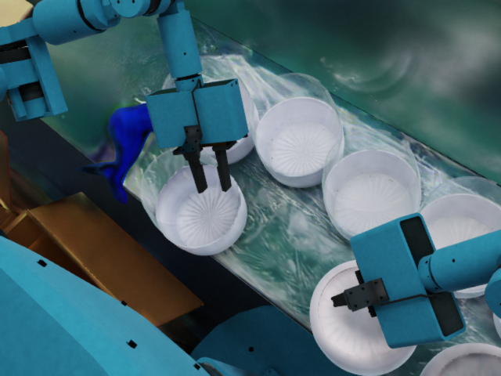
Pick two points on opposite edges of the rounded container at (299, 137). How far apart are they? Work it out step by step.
Actual size ≈ 21.0 cm
Edge pixels: (278, 75), (315, 185)
Size in pixels = √((315 − 278)² + (185 − 75)²) = 116 px
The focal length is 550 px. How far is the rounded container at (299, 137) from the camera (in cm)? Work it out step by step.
Distance = focal length × actual size ÷ size in pixels = 550 × 21.0 ÷ 116 = 99.6 cm
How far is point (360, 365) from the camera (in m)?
0.752
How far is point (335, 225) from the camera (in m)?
0.944
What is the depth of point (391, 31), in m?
1.151
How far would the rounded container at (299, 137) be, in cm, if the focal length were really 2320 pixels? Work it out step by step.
Distance = focal length × actual size ÷ size in pixels = 2320 × 21.0 ÷ 116 = 420.0 cm
